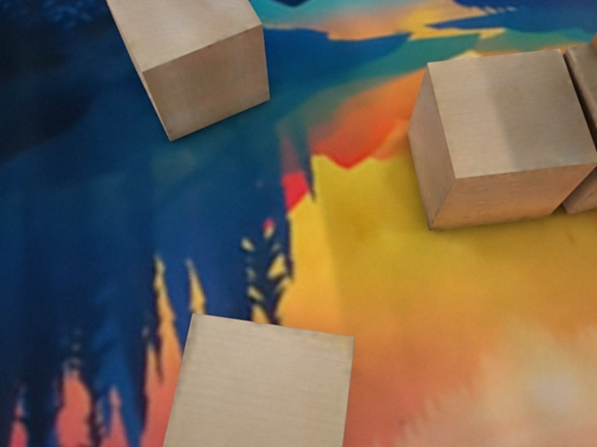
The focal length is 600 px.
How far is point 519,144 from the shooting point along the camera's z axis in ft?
0.802

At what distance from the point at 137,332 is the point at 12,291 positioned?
0.065 meters

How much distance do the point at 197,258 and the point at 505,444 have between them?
0.531 feet

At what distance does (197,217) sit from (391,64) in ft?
0.452

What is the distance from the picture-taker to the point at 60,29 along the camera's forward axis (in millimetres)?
344

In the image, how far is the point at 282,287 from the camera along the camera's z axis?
283 millimetres

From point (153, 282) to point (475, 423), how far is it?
16.0 cm

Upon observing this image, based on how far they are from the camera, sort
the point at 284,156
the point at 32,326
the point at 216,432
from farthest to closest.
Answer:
the point at 284,156, the point at 32,326, the point at 216,432

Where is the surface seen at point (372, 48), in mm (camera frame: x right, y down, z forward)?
(42, -99, 336)

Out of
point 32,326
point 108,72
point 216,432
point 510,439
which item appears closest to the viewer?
point 216,432

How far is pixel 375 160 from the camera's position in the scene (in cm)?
30.9

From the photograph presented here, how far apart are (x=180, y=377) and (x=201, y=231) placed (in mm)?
99

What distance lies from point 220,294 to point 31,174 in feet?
0.392

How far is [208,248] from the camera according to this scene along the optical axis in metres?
0.291

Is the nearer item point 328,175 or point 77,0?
point 328,175

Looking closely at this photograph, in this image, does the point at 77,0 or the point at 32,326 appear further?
the point at 77,0

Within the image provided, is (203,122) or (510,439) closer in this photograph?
(510,439)

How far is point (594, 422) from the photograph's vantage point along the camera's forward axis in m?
0.258

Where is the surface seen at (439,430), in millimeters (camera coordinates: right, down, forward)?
(61, 90, 258)

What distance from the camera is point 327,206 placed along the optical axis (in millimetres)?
299

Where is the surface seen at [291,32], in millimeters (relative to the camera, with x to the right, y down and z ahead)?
(-4, -110, 341)

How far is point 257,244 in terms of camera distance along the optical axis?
29.2 centimetres

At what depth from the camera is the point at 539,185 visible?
0.840ft
